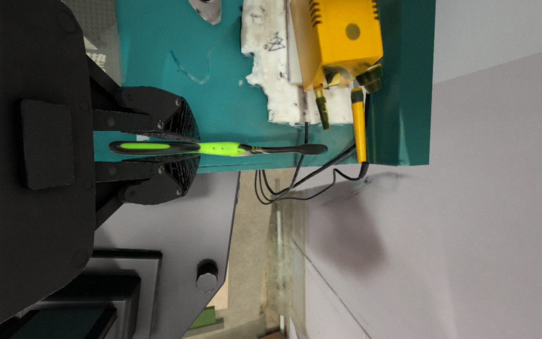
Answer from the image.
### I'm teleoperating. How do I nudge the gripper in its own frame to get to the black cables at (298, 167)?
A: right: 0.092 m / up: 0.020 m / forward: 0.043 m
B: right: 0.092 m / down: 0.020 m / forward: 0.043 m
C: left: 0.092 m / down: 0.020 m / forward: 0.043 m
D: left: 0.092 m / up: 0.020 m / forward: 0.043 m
B

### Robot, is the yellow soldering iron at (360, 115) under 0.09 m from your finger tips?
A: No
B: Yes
A

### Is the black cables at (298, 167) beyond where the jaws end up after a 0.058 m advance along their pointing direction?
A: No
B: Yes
A

